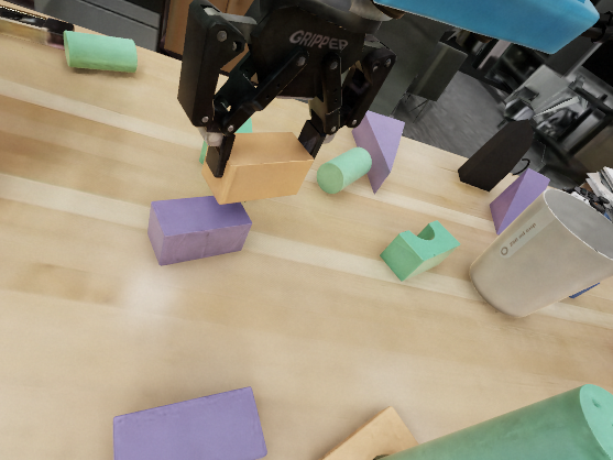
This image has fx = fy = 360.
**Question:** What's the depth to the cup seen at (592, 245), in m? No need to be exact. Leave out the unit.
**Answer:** 0.40

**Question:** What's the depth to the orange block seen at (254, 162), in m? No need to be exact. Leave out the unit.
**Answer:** 0.25

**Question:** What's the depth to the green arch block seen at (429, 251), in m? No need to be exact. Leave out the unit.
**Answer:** 0.38

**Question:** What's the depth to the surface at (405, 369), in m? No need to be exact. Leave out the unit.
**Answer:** 0.31

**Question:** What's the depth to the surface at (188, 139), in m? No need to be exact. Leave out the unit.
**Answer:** 0.40

